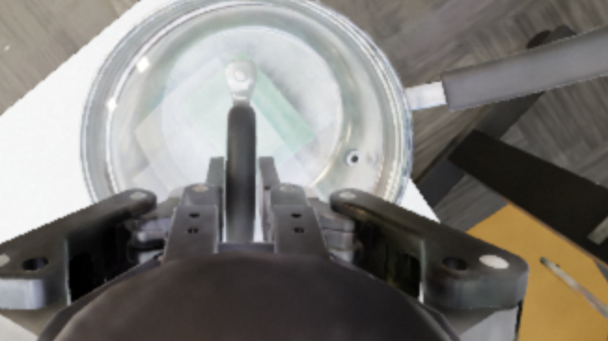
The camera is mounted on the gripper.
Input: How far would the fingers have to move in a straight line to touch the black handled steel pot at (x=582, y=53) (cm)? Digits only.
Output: 17.7
